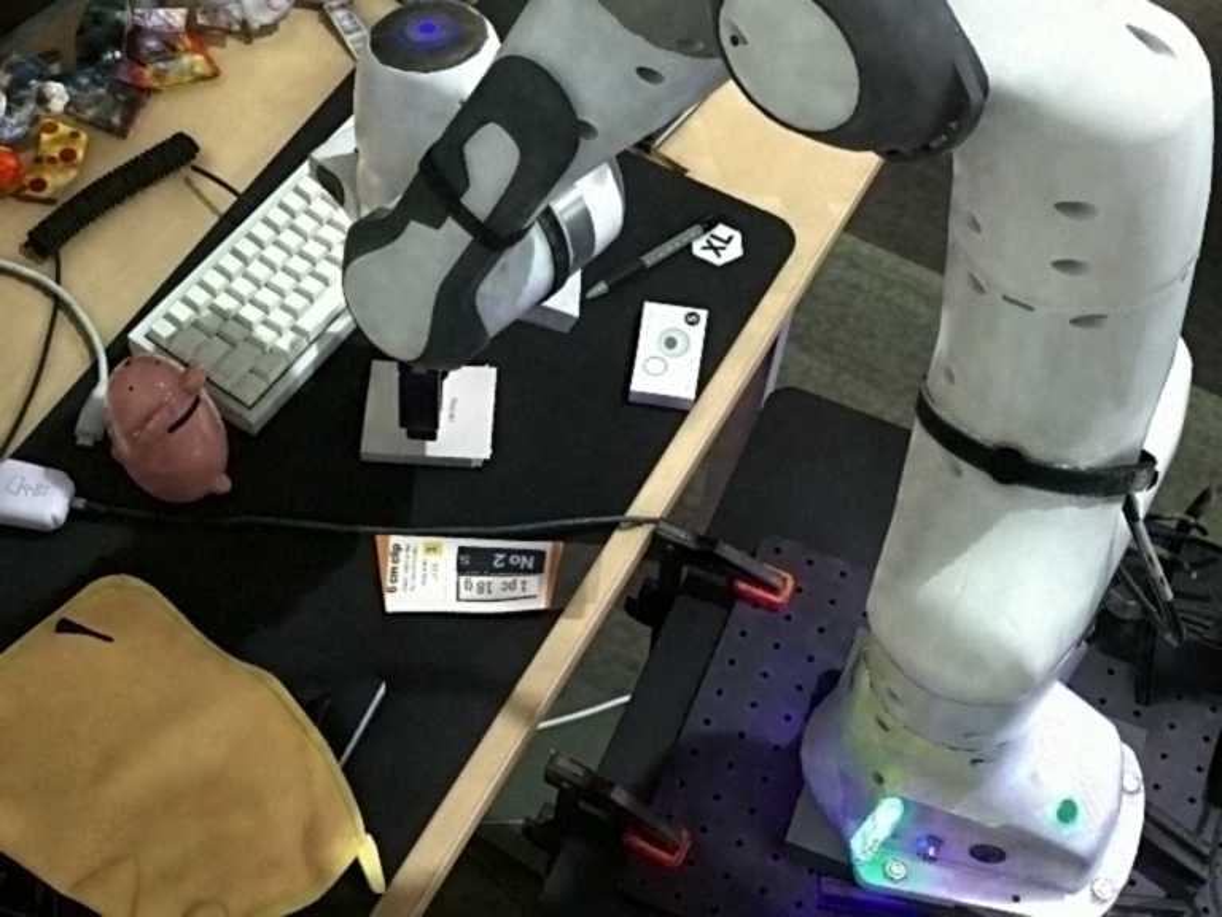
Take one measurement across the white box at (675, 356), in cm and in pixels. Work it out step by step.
Physical size ≈ 4.9 cm
Edges: (636, 350), (699, 360)
Apparent size = √((699 - 636)² + (360 - 350)²) = 64 px
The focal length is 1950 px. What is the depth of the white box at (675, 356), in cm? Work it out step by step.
Depth = focal length · physical size / apparent size = 1950 · 4.9 / 64 = 149.3 cm
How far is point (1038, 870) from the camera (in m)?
1.226
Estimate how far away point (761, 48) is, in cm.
75.8
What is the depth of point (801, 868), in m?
1.295
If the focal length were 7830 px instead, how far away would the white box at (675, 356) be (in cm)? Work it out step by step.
Depth = focal length · physical size / apparent size = 7830 · 4.9 / 64 = 599.5 cm
